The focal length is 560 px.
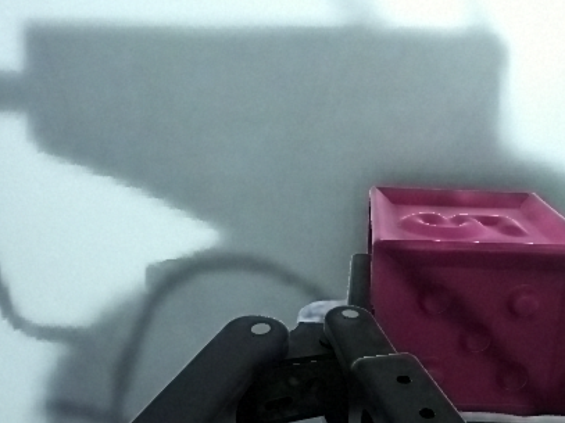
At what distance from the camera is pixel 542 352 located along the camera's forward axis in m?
0.134

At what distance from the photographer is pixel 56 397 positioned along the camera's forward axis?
0.766 ft

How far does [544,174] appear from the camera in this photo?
0.584 feet

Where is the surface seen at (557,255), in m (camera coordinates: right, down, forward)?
(0.064, 0.010, 0.122)

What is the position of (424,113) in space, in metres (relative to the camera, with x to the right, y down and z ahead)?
(0.047, -0.032, 0.177)

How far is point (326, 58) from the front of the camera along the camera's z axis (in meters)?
0.176

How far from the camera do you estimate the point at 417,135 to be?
0.180 meters

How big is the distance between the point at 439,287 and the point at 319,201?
69mm

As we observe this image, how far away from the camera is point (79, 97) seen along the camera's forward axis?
0.191 metres

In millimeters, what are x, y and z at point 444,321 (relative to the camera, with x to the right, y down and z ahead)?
(41, 27, 135)

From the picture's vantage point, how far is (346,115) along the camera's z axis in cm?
18.1

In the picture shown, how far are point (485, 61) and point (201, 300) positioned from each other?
12.9 centimetres

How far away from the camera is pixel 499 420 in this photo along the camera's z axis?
0.092 meters

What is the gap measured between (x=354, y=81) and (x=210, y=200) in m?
0.064

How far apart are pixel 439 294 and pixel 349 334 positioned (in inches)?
1.19

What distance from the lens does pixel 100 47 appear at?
0.185 metres
